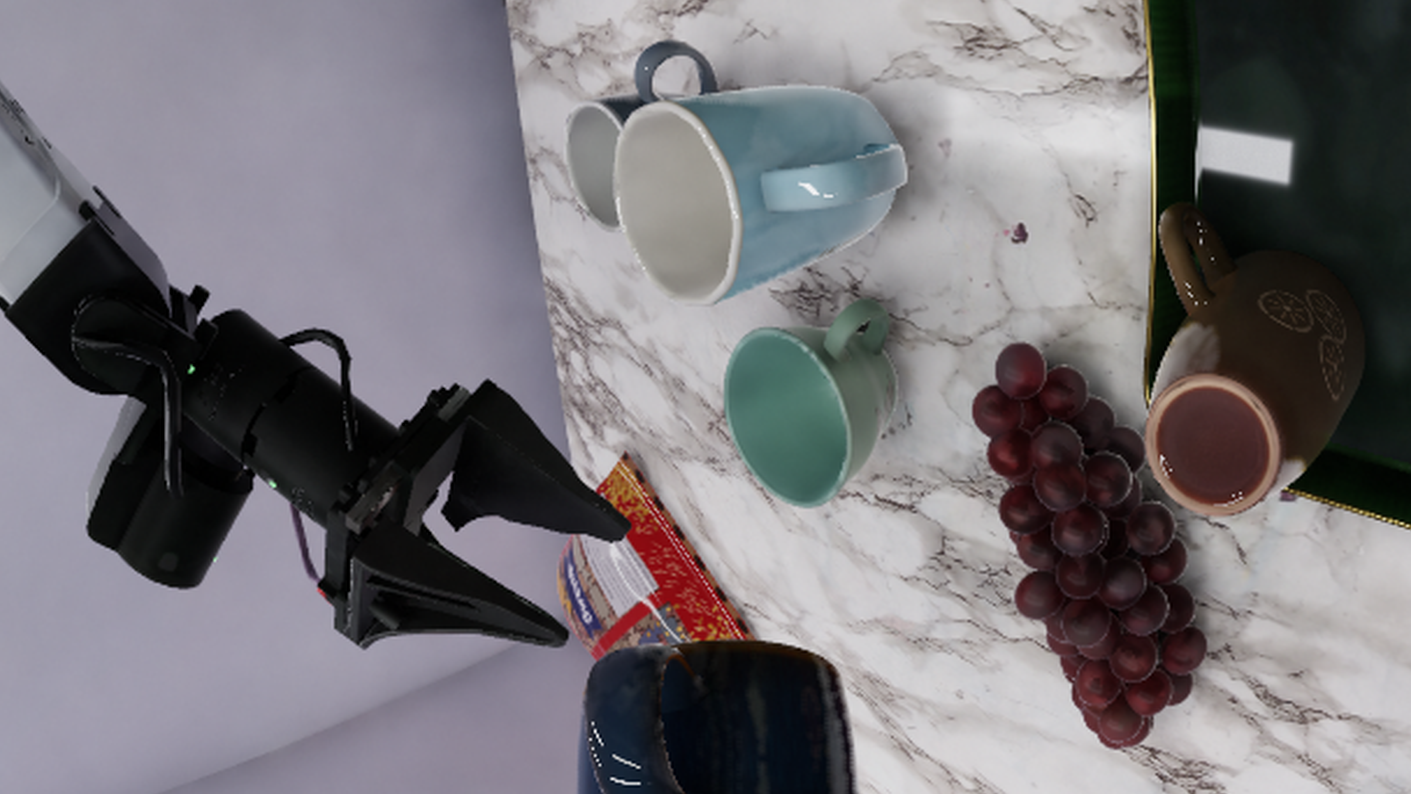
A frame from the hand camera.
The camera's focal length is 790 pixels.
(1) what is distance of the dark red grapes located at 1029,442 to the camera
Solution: 27.9 centimetres.
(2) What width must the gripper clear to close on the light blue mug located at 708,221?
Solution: 7.5 centimetres.
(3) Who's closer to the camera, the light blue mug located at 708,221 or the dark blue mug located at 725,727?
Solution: The dark blue mug.
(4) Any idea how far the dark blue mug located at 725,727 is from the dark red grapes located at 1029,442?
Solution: 19.2 centimetres.
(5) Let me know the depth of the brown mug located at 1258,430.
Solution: 16.0 centimetres.
